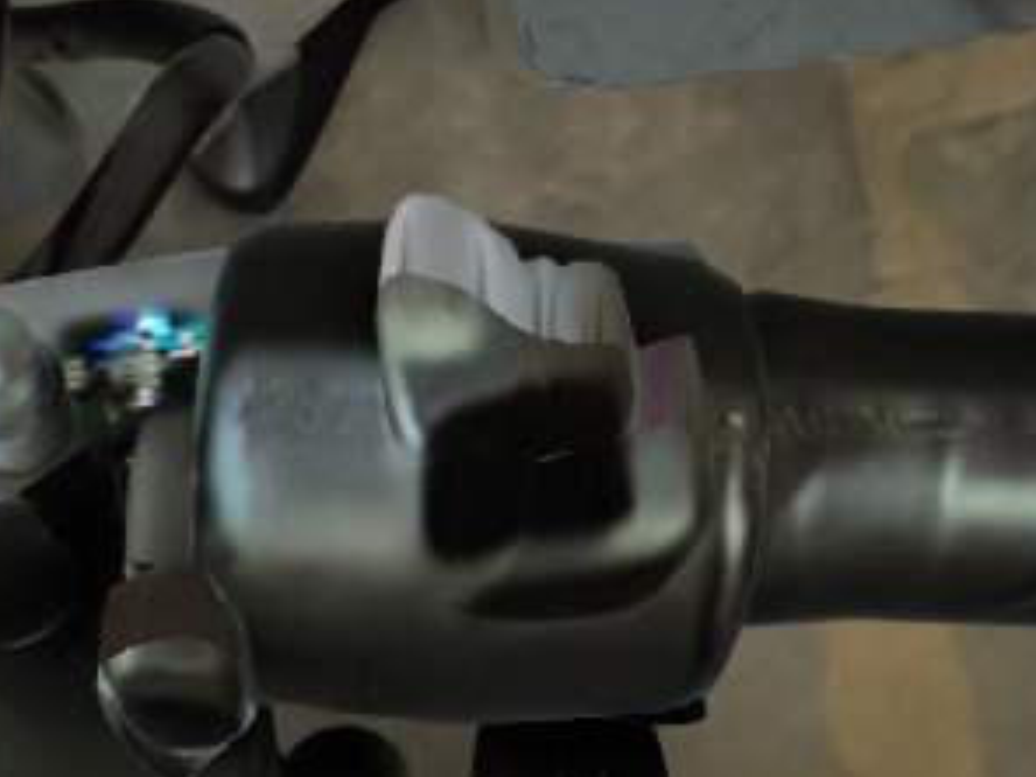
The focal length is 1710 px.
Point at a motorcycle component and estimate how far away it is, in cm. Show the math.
Position in the image: (554, 362)
Endpoints: (378, 331), (629, 316)
Size in the image = √((629 − 378)² + (331 − 316)²) = 251 px
True size ≈ 2.3 cm
Depth = focal length × true size / size in the image = 1710 × 2.3 / 251 = 15.7 cm
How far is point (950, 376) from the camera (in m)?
0.17
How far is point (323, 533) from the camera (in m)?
0.17
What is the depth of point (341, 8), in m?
1.26
